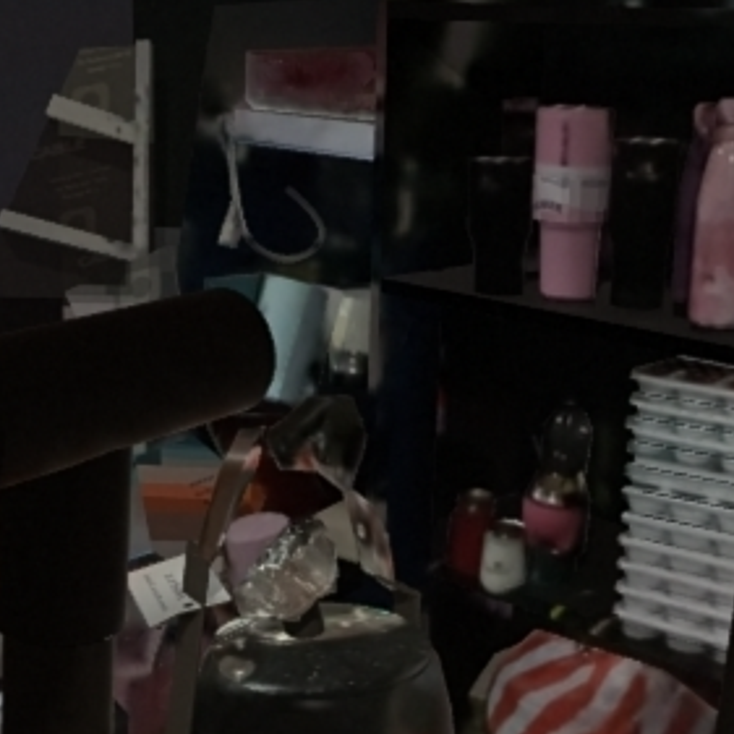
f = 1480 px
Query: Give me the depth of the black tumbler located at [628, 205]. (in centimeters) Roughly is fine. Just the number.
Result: 182
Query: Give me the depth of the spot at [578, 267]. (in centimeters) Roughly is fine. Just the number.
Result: 185
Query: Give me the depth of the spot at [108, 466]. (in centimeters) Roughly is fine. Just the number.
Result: 17
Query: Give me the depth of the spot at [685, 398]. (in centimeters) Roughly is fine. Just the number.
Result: 173
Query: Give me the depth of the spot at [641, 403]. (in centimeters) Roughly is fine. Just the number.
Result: 177
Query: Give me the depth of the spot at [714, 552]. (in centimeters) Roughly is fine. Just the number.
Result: 174
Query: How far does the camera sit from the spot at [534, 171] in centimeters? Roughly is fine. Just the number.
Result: 193
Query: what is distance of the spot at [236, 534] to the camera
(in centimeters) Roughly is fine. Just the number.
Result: 196
